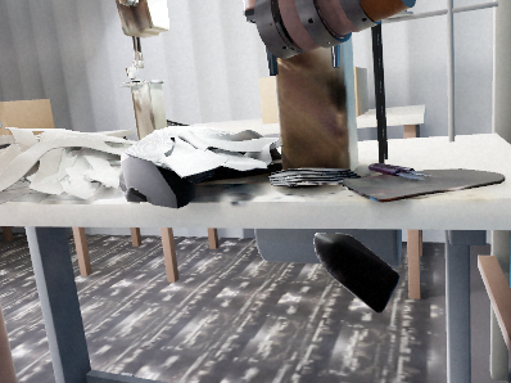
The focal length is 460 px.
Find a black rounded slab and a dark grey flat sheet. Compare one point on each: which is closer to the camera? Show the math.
Black rounded slab: at (347, 266), depth ≈ 51.2 cm
Dark grey flat sheet: at (447, 179), depth ≈ 58.2 cm
Compare the depths: 51.2 < 58.2
Closer: black rounded slab
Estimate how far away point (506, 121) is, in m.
1.189
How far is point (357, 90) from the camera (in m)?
1.882
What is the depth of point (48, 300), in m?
1.181
